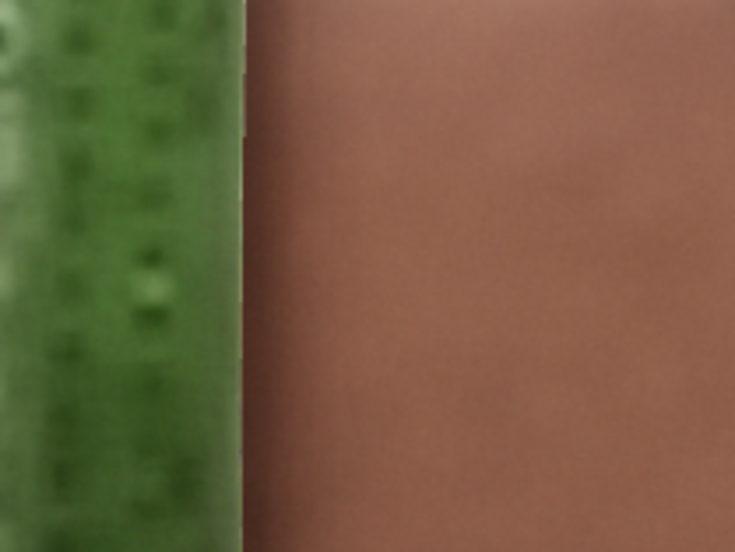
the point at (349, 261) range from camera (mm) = 122
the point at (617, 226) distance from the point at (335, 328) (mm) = 19
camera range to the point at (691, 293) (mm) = 122
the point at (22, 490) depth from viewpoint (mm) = 108
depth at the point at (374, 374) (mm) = 120
